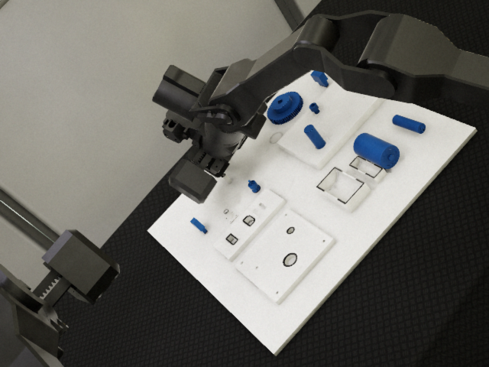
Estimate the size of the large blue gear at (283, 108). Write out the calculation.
True size ≈ 6.2 cm
Edge pixels: (271, 121), (298, 94)
Size in the image = √((298 - 271)² + (121 - 94)²) = 38 px
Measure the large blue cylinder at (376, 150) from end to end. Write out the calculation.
True size ≈ 6.6 cm
Edge pixels: (355, 139), (398, 161)
Size in the image = √((398 - 355)² + (161 - 139)²) = 48 px
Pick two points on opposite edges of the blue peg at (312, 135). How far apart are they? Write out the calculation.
True size ≈ 4.0 cm
Edge pixels: (306, 126), (322, 147)
Size in the image = √((322 - 306)² + (147 - 126)²) = 26 px
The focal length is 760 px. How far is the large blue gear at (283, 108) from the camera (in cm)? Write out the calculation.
Distance from the camera = focal length × true size / size in the image = 760 × 6.2 / 38 = 124.0 cm
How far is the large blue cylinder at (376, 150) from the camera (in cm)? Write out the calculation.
Distance from the camera = focal length × true size / size in the image = 760 × 6.6 / 48 = 104.5 cm
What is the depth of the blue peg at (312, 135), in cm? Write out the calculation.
Distance from the camera = focal length × true size / size in the image = 760 × 4.0 / 26 = 116.9 cm
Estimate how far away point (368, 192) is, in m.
1.006
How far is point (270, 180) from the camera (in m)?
1.141
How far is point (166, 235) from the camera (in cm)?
119.9
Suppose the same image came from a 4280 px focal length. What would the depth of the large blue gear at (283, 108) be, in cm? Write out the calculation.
Distance from the camera = focal length × true size / size in the image = 4280 × 6.2 / 38 = 698.3 cm
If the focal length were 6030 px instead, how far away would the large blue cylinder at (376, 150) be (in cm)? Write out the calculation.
Distance from the camera = focal length × true size / size in the image = 6030 × 6.6 / 48 = 829.1 cm
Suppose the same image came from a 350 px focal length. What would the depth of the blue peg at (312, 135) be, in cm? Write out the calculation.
Distance from the camera = focal length × true size / size in the image = 350 × 4.0 / 26 = 53.8 cm
